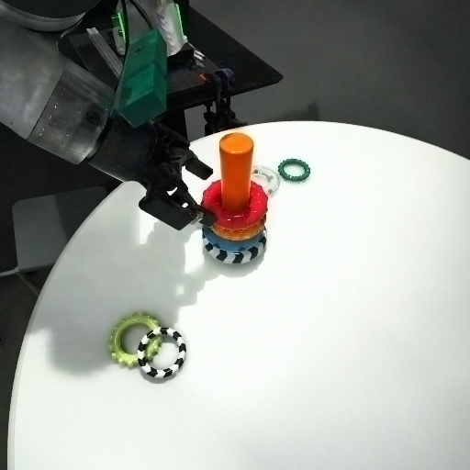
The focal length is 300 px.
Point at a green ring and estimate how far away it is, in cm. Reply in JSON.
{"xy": [285, 174], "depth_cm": 58.0}
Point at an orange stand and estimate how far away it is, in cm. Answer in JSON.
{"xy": [239, 177], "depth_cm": 36.3}
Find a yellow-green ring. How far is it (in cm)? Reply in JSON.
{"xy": [139, 319], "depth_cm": 40.4}
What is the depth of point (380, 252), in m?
0.488
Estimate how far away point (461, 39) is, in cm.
137.6
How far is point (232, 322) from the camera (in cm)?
41.5
